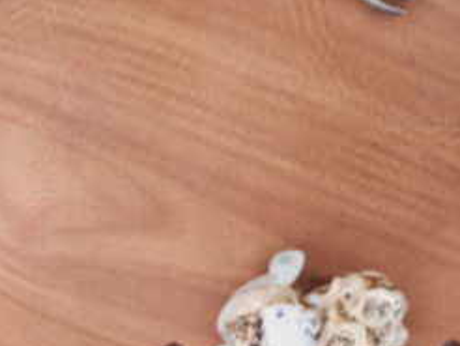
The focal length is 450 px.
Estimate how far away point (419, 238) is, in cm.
16.1
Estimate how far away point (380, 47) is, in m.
0.147
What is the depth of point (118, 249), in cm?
16.2
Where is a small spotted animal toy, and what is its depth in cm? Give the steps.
Position in the image: (356, 341)
Endpoints: (222, 309), (401, 323)
Size in pixels = sqrt((401 - 222)**2 + (323 - 309)**2) = 180 px
Actual size ~ 5.8 cm
Depth = focal length * actual size / size in pixels = 450 * 5.8 / 180 = 14.5 cm
